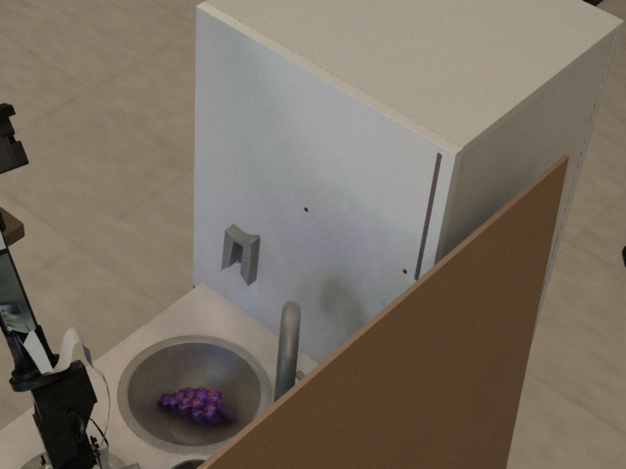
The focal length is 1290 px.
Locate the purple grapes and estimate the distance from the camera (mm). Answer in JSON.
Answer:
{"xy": [194, 403], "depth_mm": 1382}

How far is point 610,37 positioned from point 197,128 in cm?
42.8

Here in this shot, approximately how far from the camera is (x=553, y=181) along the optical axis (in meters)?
1.21

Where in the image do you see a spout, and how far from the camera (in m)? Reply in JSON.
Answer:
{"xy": [288, 310], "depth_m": 1.242}

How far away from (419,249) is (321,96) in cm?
16.9

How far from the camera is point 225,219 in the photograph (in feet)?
4.56

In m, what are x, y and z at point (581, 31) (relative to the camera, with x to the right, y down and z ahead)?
(0.262, -0.198, 1.254)

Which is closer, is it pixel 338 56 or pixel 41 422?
pixel 41 422

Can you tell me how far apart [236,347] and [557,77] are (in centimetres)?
46.6

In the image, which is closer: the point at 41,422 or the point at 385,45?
the point at 41,422

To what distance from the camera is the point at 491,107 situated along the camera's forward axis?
1.16 metres

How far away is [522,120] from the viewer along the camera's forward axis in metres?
1.20

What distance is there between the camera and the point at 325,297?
52.70 inches

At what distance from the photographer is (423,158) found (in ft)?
3.72

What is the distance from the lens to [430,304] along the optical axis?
3.657ft

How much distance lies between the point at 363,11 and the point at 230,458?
0.50 metres

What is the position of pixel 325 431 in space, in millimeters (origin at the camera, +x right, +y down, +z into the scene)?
(10, 164, 1064)

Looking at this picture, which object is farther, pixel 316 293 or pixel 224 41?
pixel 316 293

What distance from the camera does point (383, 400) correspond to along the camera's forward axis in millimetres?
1130
